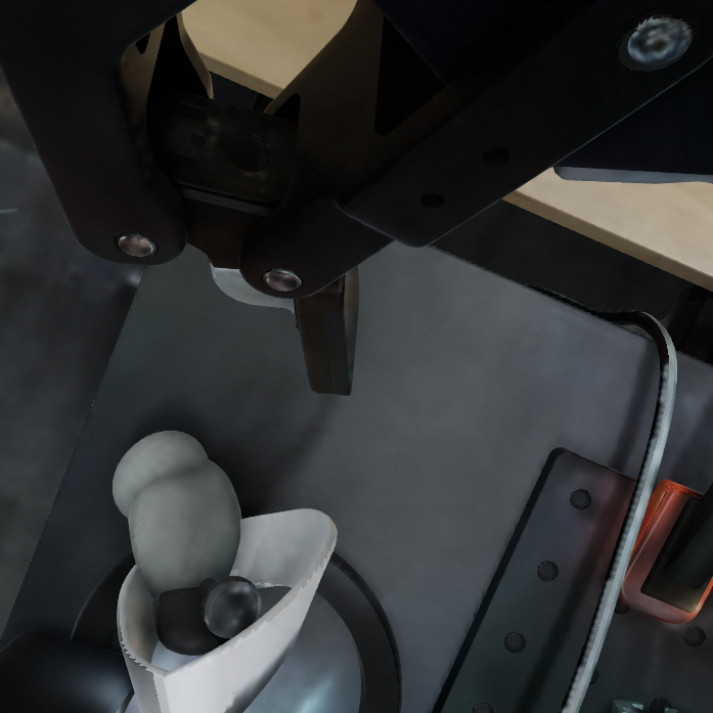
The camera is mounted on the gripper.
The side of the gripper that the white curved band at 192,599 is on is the left.
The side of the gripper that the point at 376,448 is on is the left.
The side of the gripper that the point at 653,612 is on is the right.
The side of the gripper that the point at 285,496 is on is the left.
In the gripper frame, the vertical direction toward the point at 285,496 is up.
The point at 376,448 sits 29.7 cm from the camera.
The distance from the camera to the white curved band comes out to 24.0 cm.
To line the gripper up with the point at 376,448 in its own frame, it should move 3.1 cm left and 3.6 cm up.
